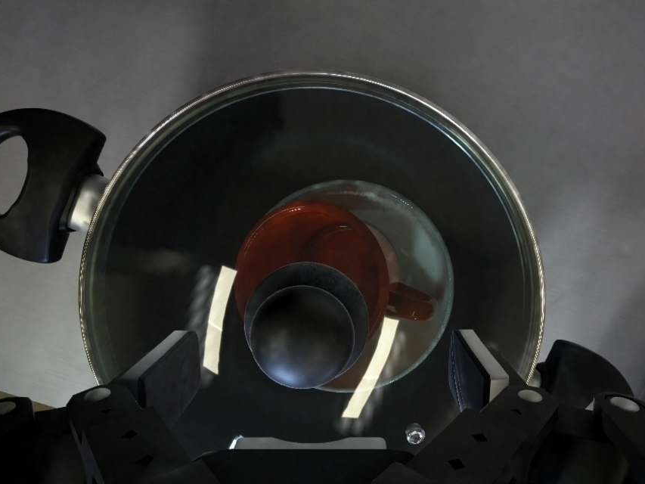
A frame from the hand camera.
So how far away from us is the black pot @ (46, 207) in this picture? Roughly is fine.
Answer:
Around 9 in
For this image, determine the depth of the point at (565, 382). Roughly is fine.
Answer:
Around 9 in
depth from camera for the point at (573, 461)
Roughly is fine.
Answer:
Around 3 in
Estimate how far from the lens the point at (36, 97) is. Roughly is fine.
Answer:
Around 13 in
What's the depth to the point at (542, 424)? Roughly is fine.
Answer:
Around 3 in
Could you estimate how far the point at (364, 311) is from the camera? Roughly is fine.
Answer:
Around 8 in
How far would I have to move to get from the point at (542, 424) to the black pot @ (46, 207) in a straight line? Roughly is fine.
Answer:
Around 10 in
